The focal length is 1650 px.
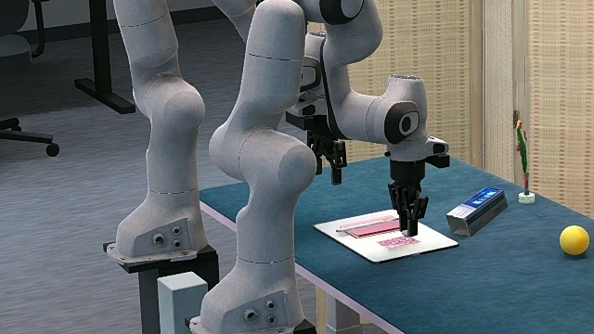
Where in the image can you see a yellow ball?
(579, 240)

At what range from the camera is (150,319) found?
3672 mm

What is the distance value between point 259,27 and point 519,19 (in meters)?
1.35

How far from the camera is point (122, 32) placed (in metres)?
3.47

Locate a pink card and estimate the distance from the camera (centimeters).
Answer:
(388,243), 362.7 centimeters

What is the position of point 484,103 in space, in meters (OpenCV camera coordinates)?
(0.545, -0.184, 4.772)

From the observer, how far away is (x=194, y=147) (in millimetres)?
3549

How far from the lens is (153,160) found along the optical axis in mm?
3546

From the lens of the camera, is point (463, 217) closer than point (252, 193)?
No

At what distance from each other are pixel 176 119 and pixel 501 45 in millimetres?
1288

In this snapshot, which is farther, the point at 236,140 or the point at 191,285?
the point at 191,285

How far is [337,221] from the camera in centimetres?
378.7

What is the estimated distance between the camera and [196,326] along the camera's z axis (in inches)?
125.10

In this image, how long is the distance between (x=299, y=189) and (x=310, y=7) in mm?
341

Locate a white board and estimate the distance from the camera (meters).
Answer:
(426, 235), 3.674 meters

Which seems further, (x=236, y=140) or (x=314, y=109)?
(x=314, y=109)

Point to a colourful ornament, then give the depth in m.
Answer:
(528, 199), 3.874 m

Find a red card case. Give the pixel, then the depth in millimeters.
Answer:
(395, 225), 3718 millimeters

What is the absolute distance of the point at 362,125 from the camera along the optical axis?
3.38m

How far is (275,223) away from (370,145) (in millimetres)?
1729

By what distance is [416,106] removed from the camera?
11.177 feet

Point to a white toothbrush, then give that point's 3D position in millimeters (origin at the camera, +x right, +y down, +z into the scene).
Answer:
[355,226], at (133, 135, 3703)

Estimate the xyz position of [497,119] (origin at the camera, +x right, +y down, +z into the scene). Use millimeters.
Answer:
(554, -132, 4561)
